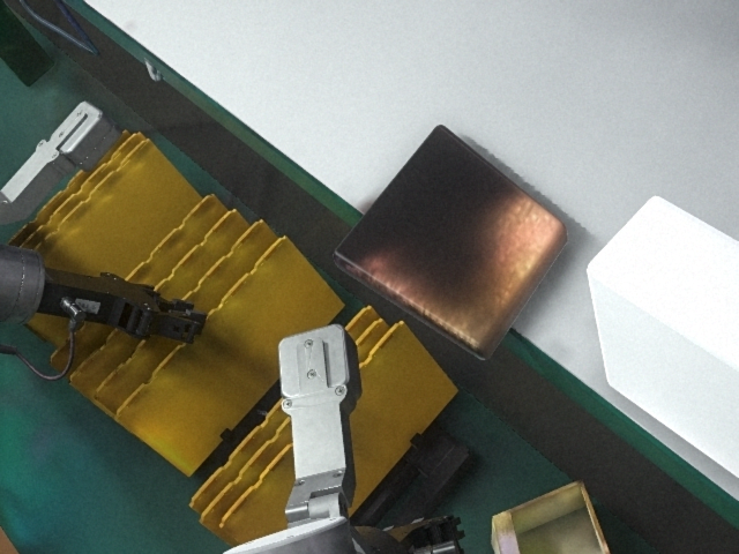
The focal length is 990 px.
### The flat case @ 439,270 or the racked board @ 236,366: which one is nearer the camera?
the flat case

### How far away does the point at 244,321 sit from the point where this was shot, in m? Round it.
about 0.90 meters

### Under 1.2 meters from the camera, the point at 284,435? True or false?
true

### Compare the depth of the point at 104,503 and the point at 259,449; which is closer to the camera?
the point at 259,449

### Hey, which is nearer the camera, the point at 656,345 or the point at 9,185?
the point at 656,345

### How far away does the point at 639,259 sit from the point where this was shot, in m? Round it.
about 0.31 meters

